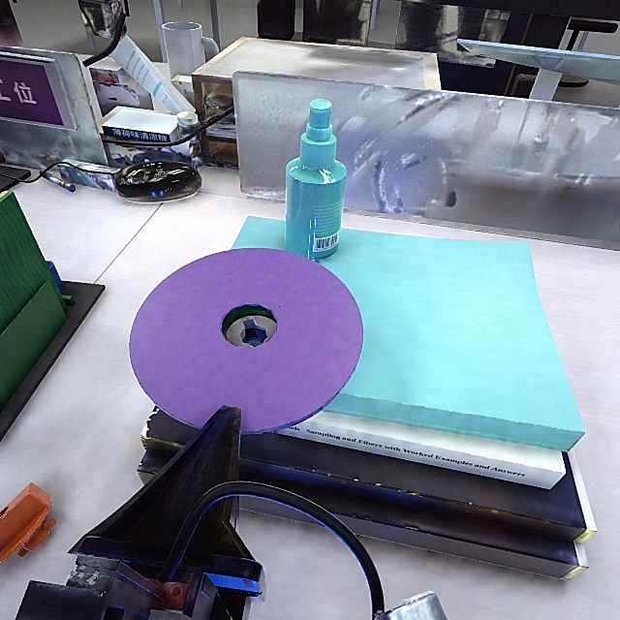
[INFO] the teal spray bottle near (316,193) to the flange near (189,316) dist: 5 inches
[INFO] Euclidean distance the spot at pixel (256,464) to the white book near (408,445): 4 inches
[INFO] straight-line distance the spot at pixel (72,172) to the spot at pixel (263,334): 19 inches
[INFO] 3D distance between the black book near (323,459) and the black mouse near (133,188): 18 inches
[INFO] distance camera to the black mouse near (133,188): 23 inches
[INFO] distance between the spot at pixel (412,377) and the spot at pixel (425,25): 30 inches
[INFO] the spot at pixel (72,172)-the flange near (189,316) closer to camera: the flange near (189,316)
